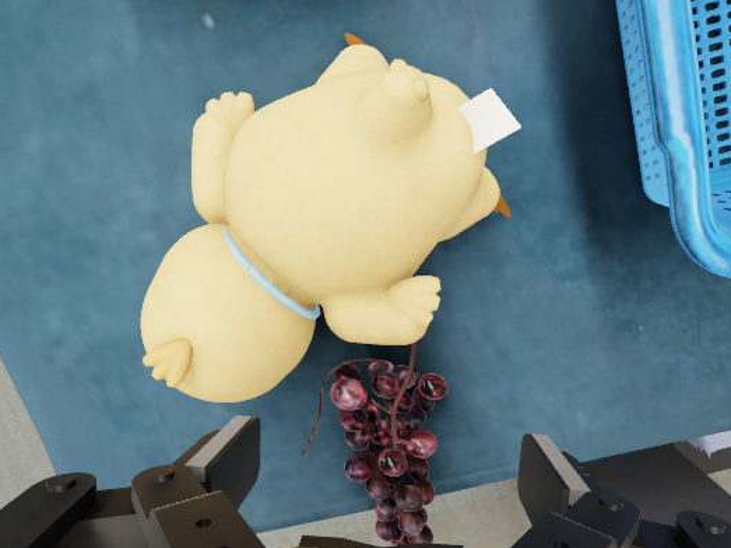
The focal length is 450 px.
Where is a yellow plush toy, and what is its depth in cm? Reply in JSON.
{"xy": [274, 207], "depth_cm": 20.5}
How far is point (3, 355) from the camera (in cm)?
33.2
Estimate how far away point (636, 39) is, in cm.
23.5
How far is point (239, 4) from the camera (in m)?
0.279
